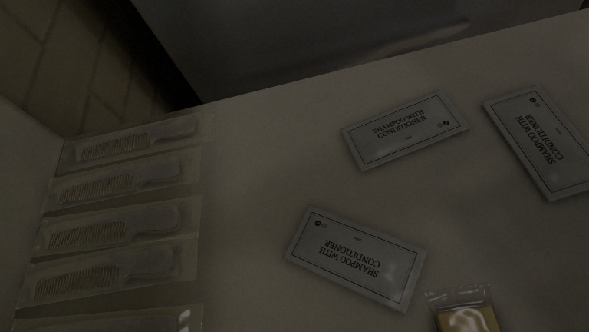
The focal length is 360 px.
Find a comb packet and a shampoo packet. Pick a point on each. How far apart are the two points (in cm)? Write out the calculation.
Comb packet: pixel (175, 220), depth ≈ 31.0 cm
Shampoo packet: pixel (525, 110), depth ≈ 28.2 cm
Gap across the image ≈ 29.7 cm
Depth gap = 31.0 − 28.2 = 2.8 cm
Total distance = √(gap across the image² + depth gap²) = √(29.7² + 2.8²) = 29.8 cm
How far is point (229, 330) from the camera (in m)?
0.259
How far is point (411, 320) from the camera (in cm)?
23.5
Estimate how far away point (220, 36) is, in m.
0.544
